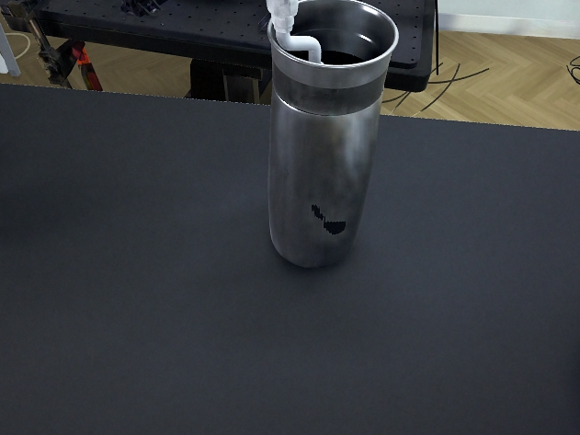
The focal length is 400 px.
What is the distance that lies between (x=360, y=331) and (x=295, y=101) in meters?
0.223

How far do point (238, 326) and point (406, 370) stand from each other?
156mm

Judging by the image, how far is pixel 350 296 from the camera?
1.301ft

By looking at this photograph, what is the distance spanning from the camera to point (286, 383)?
34.8 cm

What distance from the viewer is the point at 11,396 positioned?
34.0 centimetres

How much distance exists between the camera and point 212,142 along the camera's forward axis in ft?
1.716

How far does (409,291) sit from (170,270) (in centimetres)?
24.1

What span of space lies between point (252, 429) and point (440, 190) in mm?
328

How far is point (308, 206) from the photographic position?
332 millimetres

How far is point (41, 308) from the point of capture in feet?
1.269

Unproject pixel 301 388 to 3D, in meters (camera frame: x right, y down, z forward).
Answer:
(0.009, 0.146, 0.346)

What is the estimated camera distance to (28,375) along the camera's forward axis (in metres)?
0.351

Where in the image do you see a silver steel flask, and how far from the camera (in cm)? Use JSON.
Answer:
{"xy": [311, 189], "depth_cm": 31.5}

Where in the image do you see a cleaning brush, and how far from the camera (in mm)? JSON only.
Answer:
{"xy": [284, 19], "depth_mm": 236}

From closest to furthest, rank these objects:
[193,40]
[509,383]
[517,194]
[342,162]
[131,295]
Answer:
[342,162]
[509,383]
[131,295]
[517,194]
[193,40]

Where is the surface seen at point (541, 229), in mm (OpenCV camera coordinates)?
(278, 13, 446)

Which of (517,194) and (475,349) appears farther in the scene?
(517,194)

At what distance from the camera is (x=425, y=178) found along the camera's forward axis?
0.488m

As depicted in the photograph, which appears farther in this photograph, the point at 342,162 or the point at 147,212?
the point at 147,212
